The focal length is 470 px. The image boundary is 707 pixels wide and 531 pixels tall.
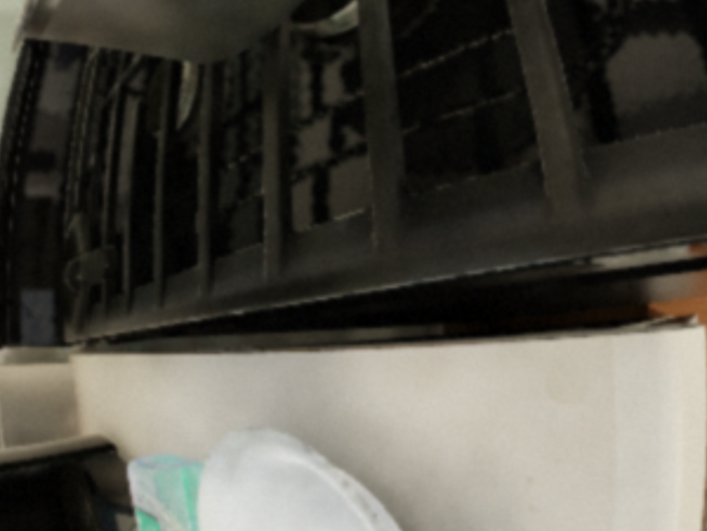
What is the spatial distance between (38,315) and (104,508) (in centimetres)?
22.7

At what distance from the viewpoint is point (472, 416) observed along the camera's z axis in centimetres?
14.4

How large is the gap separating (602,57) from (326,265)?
4.42 inches

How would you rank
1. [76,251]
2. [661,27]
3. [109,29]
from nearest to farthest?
1. [661,27]
2. [109,29]
3. [76,251]

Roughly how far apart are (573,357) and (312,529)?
0.141m

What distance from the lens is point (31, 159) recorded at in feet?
1.391

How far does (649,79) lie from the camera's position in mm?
115

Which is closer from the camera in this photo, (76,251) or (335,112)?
(335,112)

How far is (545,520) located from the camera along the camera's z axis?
12.2 cm

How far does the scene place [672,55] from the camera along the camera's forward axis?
11.0 cm

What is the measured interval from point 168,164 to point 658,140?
9.16 inches

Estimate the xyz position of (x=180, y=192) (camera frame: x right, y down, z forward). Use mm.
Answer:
(-141, -61, 364)

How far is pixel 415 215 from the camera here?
0.417 feet

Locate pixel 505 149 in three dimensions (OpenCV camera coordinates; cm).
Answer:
(5.0, -3.9, 14.9)

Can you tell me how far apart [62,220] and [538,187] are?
0.494 meters

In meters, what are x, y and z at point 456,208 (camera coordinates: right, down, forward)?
(0.026, -0.015, 0.118)

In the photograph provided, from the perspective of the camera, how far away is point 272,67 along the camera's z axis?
0.176 meters

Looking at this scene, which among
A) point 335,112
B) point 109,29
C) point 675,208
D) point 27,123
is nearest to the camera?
point 675,208

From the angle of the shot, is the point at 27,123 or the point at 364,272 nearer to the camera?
the point at 364,272

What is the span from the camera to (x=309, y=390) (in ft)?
0.651

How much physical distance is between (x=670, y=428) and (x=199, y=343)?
26.74 inches

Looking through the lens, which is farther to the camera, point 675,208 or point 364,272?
point 364,272

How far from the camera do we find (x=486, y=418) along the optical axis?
0.141 m
